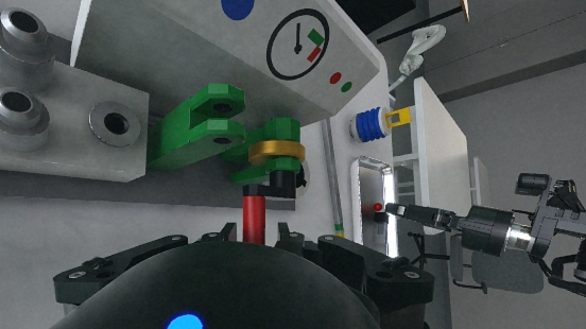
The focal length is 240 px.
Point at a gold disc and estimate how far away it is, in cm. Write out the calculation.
Pixel: (275, 148)
Edges: (248, 154), (304, 149)
Size in the image = sqrt((304 - 248)^2 + (154 - 149)^2) = 56 px
Actual size: about 4.5 cm
Depth = focal length * actual size / size in the image = 240 * 4.5 / 56 = 19.3 cm
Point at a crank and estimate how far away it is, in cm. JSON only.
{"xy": [285, 184], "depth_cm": 18.7}
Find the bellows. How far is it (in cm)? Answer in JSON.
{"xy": [361, 124], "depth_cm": 43.5}
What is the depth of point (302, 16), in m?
0.127
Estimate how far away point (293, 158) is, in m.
0.189
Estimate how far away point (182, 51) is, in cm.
12.9
